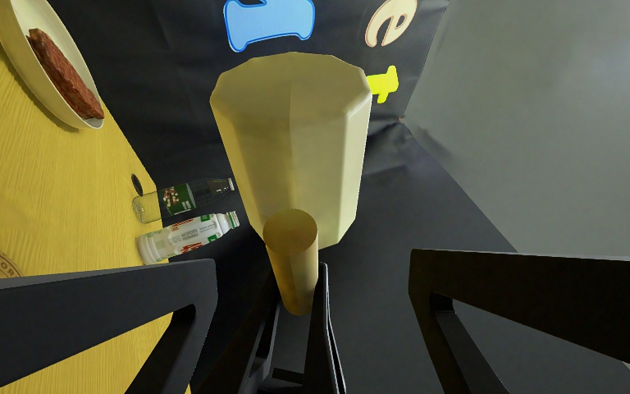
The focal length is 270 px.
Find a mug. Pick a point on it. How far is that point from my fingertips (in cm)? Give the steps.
Where the fingertips would meet: at (312, 275), depth ≈ 8.2 cm
Mug: at (304, 191), depth ≈ 14.4 cm
Ahead = object depth - fingertip depth = 14.4 - 8.2 = 6.2 cm
Right of the fingertips ≈ -0.5 cm
Down from the fingertips ≈ -2.6 cm
Total distance = sqrt(ahead^2 + right^2 + down^2) = sqrt(6.2^2 + (-0.5)^2 + (-2.6)^2) = 6.7 cm
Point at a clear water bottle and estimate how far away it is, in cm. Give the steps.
Pixel: (142, 207)
Opposite edges: (181, 183), (188, 210)
Apparent span = sqrt((188 - 181)^2 + (210 - 183)^2) = 28 px
Actual span ≈ 6.2 cm
Distance from the camera = focal length * actual span / apparent span = 270 * 6.2 / 28 = 59.8 cm
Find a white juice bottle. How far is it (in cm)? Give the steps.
Pixel: (200, 232)
Opposite edges: (183, 221), (192, 249)
Apparent span = sqrt((192 - 183)^2 + (249 - 221)^2) = 29 px
Actual span ≈ 6.2 cm
Distance from the camera = focal length * actual span / apparent span = 270 * 6.2 / 29 = 57.7 cm
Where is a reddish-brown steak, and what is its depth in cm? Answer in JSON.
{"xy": [70, 86], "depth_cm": 40.7}
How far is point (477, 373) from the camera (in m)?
0.055
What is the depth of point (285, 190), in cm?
14.4
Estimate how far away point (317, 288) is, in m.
0.142
